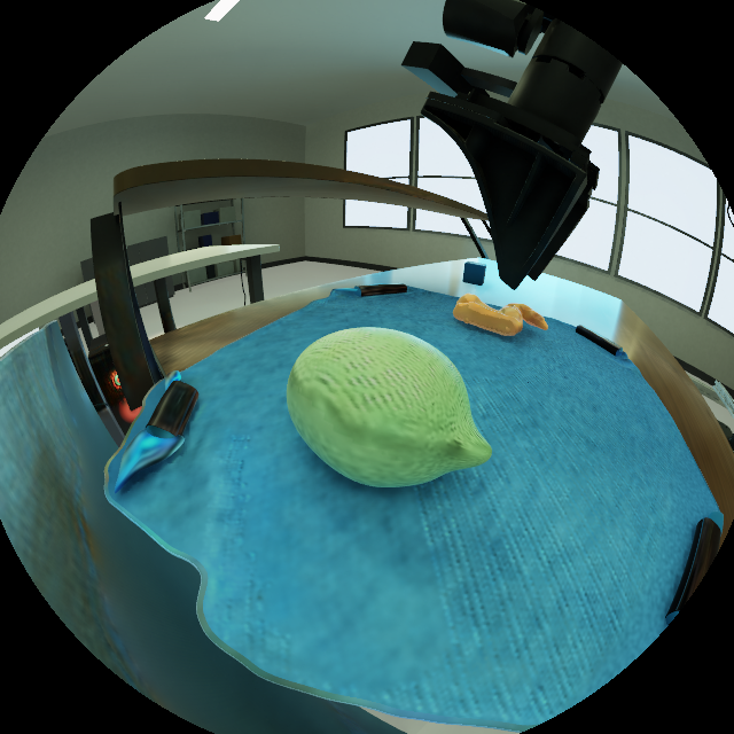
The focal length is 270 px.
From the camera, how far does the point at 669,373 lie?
0.147 m

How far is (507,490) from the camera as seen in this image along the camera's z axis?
0.073 meters

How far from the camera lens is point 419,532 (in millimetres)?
63

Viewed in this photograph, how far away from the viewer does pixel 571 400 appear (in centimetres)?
11.3

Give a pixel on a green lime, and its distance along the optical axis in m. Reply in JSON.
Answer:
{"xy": [373, 434], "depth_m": 0.054}

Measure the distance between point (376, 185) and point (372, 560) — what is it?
0.308 meters

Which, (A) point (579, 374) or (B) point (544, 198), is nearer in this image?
(B) point (544, 198)

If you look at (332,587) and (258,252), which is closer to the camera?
(332,587)

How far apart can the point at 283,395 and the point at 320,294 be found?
17.5 centimetres

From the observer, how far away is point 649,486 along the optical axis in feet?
0.197

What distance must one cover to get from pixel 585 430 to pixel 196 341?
0.237 meters

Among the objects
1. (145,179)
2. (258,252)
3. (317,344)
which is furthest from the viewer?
(258,252)

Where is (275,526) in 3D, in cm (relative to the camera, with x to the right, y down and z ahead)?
(-2.5, 4.3, 6.3)

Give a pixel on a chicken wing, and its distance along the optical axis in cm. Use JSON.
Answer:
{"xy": [466, 313], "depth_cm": 19.0}

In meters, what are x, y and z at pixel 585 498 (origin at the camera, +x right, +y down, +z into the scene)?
(0.075, 0.045, 0.065)

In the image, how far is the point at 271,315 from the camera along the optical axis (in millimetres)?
210

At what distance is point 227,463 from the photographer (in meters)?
0.079

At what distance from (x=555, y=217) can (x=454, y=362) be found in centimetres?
9.5

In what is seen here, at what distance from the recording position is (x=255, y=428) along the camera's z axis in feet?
0.315
